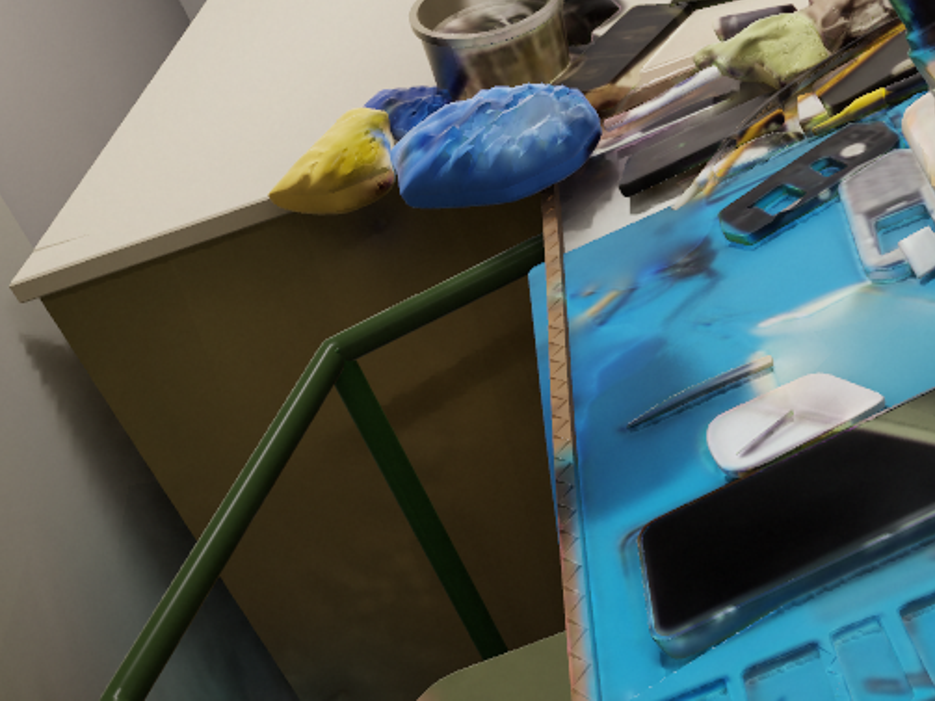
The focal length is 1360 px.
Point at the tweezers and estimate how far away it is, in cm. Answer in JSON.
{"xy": [757, 363], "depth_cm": 67.5}
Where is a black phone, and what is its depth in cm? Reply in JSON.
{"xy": [764, 555], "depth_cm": 54.6}
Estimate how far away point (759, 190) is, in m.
0.828
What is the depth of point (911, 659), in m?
0.478
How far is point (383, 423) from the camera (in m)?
0.972
